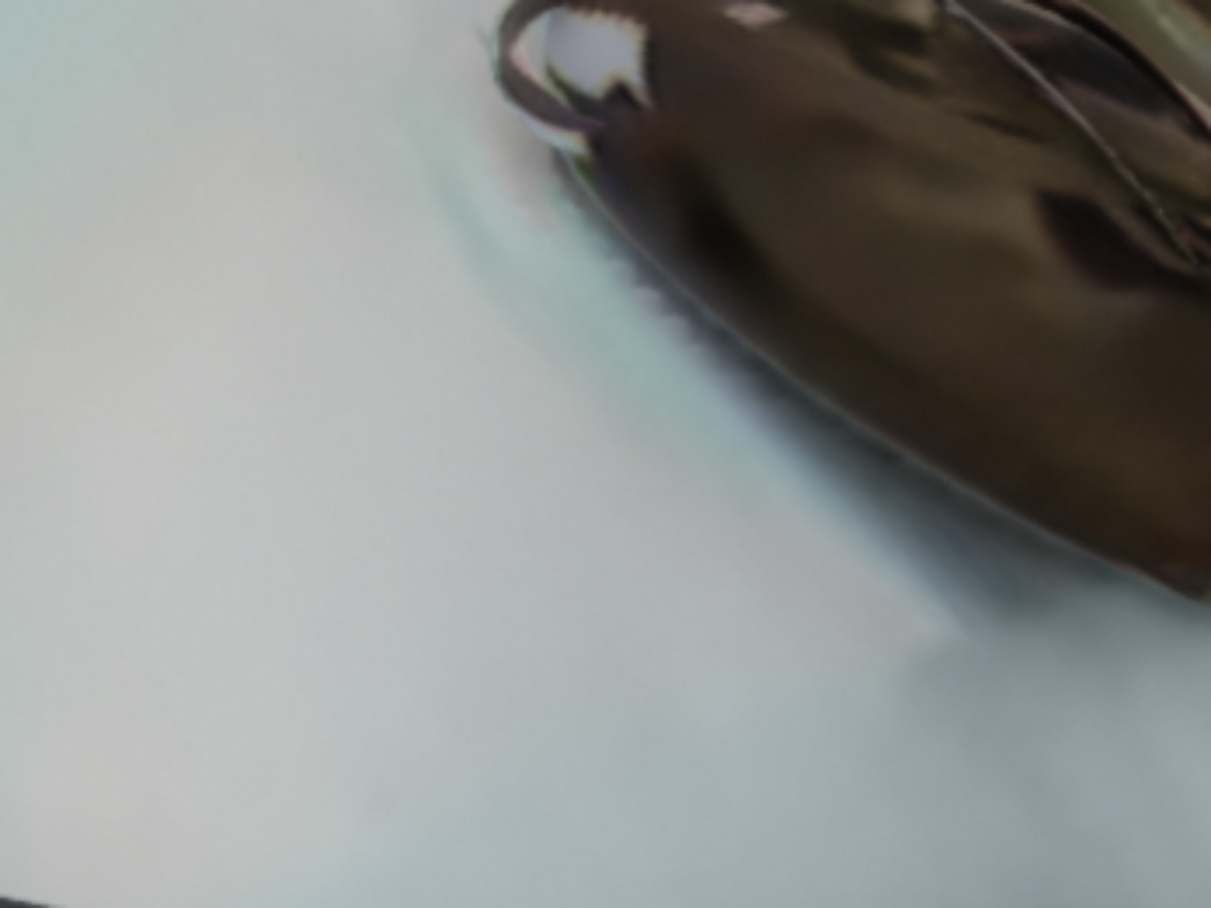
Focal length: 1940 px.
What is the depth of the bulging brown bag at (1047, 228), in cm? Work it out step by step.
Actual size ≈ 21.1 cm
Endpoints: (922, 465), (1143, 49)
Apparent size = √((1143 - 922)² + (465 - 49)²) = 471 px
Distance = focal length × actual size / apparent size = 1940 × 21.1 / 471 = 86.9 cm
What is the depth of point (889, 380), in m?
0.868
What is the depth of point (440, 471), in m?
0.831
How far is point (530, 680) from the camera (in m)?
0.794
